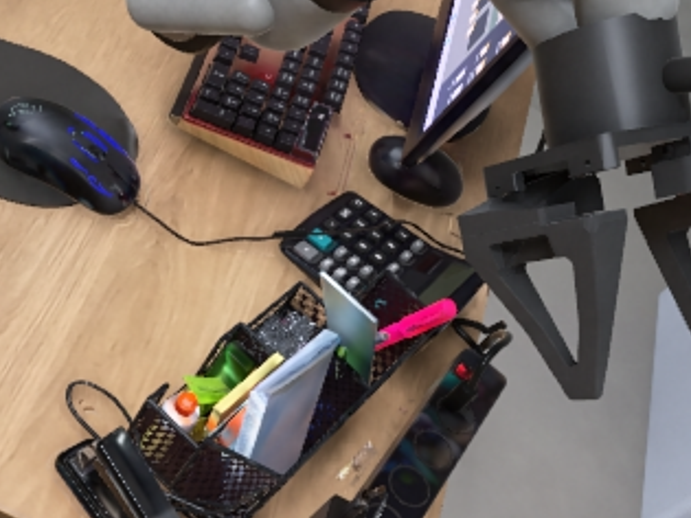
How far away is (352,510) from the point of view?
0.636 m

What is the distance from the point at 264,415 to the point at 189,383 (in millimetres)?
132

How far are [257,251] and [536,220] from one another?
49.6 cm

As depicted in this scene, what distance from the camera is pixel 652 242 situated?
50.9cm

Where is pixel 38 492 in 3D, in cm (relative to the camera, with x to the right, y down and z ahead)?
(-20.7, 15.7, 65.4)

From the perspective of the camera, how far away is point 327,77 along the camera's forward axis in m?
1.024

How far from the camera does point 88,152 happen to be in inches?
31.98

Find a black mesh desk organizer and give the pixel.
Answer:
(185,464)

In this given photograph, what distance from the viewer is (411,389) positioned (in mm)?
867

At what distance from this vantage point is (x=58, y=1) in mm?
962

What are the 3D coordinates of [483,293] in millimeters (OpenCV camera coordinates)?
(126, 34, 982)

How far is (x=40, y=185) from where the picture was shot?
0.814 m

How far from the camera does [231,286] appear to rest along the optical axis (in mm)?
845
